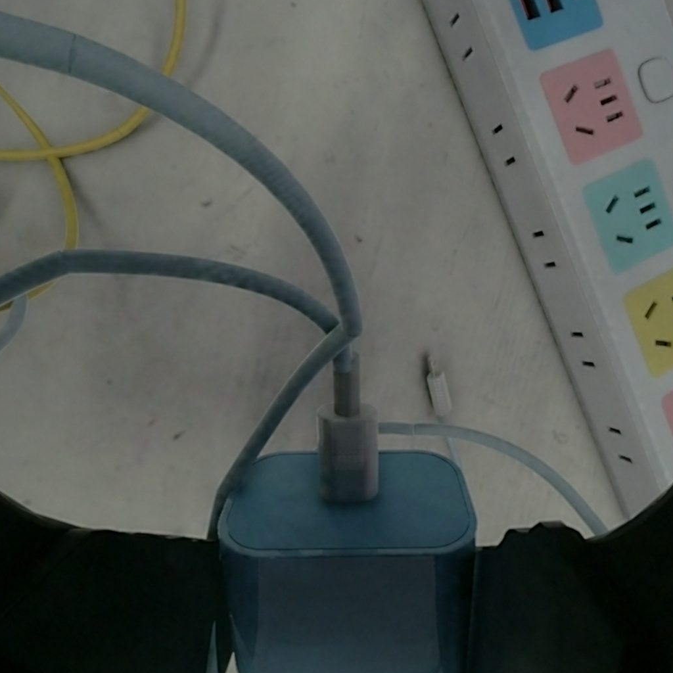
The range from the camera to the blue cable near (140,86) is 3.8 cm.
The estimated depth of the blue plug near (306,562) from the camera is 7.5 cm.
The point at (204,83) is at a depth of 17.0 cm.
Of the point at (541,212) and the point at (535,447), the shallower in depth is the point at (541,212).
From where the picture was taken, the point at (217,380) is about 17.6 cm away.
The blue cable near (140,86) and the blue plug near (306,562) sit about 6.6 cm from each other.
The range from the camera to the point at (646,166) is 17.0 cm.
